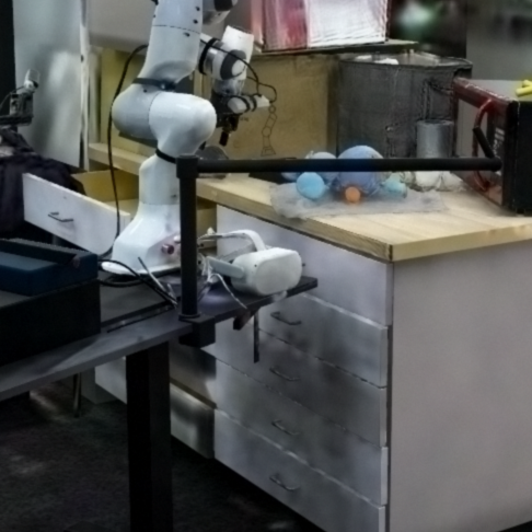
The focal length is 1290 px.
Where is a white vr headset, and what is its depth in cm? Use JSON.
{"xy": [264, 276], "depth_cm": 280.2}
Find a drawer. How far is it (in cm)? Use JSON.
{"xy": [356, 523], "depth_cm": 303.7}
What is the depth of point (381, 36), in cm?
397.0
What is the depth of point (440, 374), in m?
3.00
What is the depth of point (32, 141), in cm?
453.7
